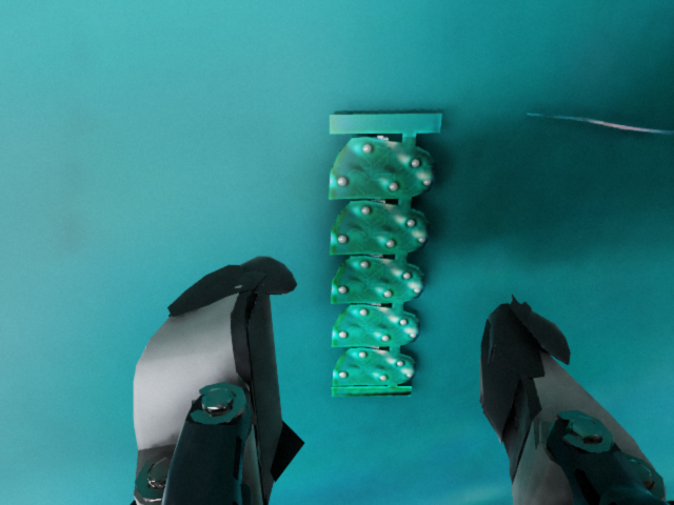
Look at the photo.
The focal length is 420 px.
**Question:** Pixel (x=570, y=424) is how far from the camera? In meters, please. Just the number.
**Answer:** 0.071

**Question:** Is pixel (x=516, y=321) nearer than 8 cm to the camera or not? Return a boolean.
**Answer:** false

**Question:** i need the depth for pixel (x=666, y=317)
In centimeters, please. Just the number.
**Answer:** 16.7

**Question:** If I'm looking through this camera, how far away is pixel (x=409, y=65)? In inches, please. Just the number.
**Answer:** 4.9

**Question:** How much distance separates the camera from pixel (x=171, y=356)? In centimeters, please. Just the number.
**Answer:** 7.3

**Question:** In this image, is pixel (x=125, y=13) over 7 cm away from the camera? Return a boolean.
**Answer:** true

